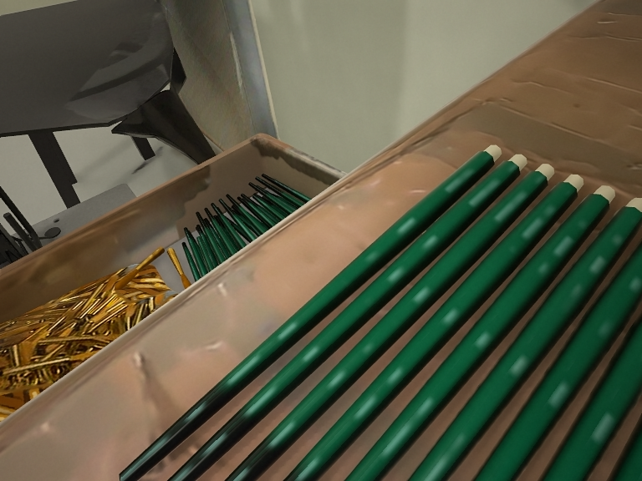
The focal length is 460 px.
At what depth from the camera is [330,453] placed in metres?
0.088

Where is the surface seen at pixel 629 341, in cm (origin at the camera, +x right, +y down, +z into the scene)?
(6.4, 2.1, 9.5)

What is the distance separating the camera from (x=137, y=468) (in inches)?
3.59

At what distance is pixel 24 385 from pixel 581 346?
318 millimetres

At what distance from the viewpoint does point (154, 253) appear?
16.46 inches

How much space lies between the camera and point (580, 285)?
0.105 m

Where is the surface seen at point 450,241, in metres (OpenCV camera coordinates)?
(0.035, 0.000, 0.123)

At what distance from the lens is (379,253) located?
0.121 metres

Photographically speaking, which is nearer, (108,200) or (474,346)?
(474,346)

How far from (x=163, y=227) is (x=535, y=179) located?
35.7 cm

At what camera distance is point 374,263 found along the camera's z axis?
0.391ft

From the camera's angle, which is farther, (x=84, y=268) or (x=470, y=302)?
(x=84, y=268)

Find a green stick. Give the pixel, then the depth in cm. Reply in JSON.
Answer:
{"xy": [221, 441], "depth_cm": 9.2}

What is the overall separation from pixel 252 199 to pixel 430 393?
40.6 cm

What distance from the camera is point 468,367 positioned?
0.096m

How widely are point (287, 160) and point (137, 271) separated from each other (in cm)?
17.1

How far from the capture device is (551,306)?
103 millimetres

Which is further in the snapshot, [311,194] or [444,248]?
[311,194]
